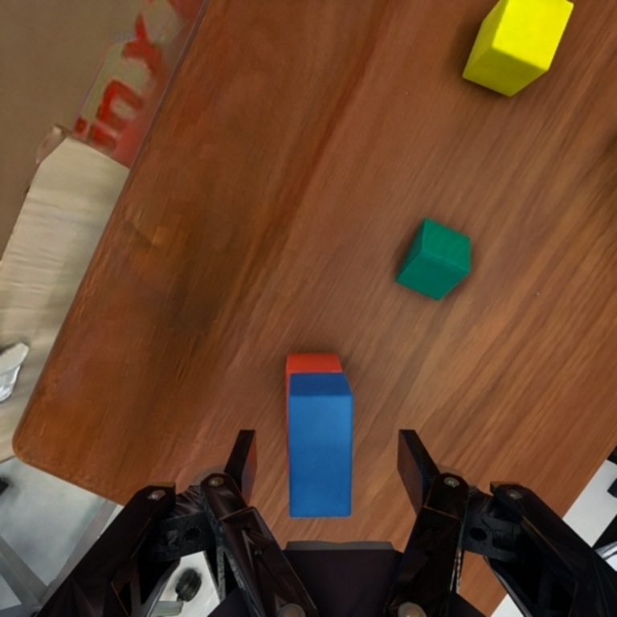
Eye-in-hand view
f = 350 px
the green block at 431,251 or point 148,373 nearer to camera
The green block at 431,251

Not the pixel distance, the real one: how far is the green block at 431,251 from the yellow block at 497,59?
0.091 metres

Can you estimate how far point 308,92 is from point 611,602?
0.221 metres

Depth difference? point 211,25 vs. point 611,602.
0.099 metres

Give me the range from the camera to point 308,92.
0.187 metres

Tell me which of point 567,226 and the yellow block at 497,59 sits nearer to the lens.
The yellow block at 497,59

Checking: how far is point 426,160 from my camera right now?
0.195 metres

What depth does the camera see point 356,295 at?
0.206 metres

